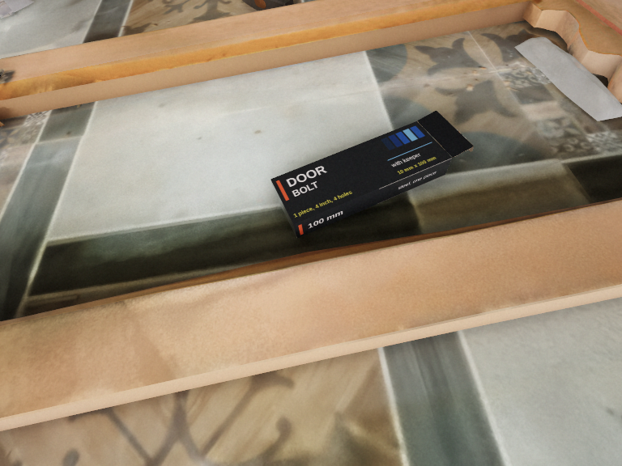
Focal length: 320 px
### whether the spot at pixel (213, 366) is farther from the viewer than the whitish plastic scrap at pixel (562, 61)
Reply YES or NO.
NO

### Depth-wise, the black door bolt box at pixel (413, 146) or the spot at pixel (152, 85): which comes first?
the black door bolt box at pixel (413, 146)

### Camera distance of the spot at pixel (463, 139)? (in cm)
25.3 cm

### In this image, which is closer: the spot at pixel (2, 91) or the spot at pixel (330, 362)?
the spot at pixel (330, 362)

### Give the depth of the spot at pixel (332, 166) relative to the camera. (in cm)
25.5 cm

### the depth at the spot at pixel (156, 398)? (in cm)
19.7 cm

